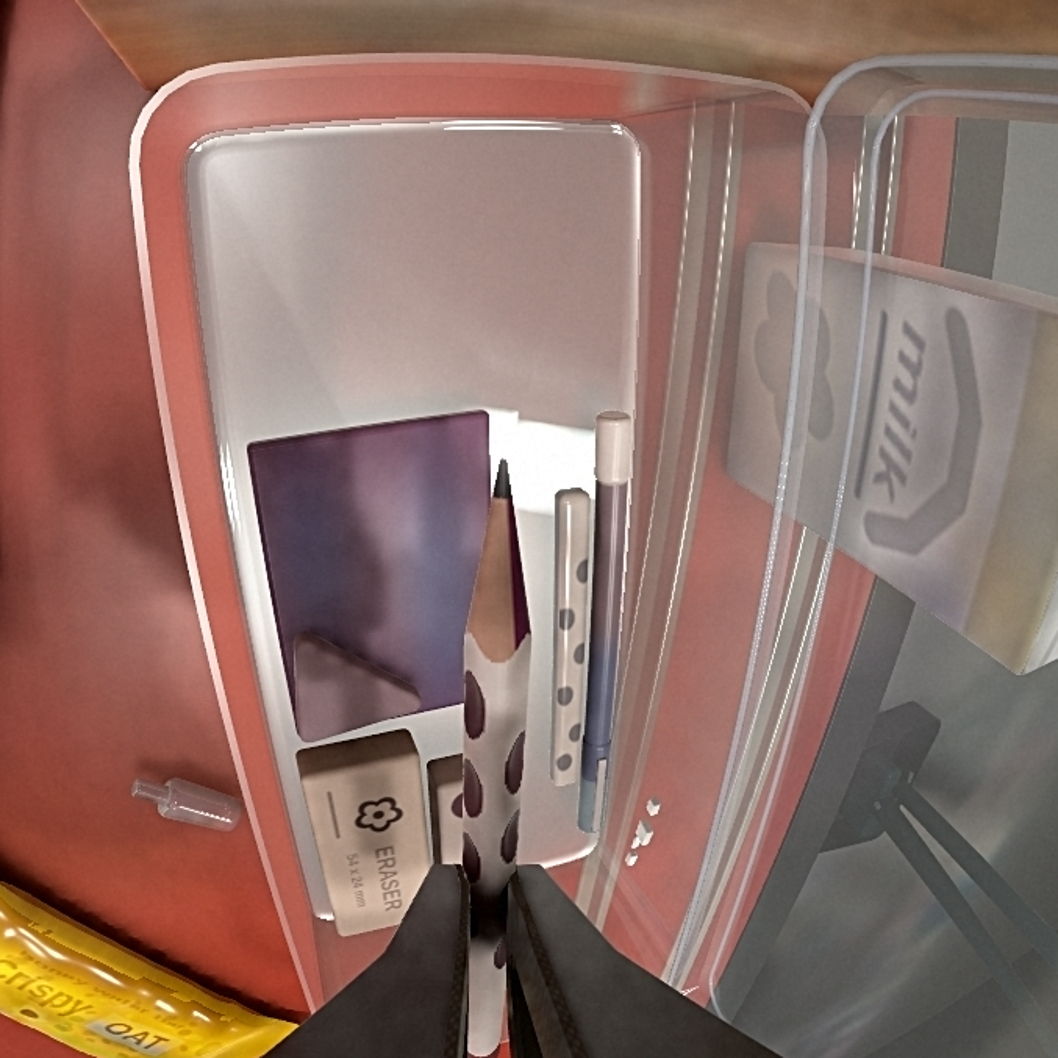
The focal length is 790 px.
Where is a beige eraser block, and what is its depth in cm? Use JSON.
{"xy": [383, 788], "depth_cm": 15.1}
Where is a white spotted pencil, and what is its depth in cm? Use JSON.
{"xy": [502, 693], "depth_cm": 8.6}
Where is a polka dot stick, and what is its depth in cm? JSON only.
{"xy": [569, 543], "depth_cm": 14.5}
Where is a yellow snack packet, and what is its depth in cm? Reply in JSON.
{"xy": [121, 996], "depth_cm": 15.8}
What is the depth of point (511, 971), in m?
0.098
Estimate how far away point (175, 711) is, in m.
0.145
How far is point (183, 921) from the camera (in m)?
0.170
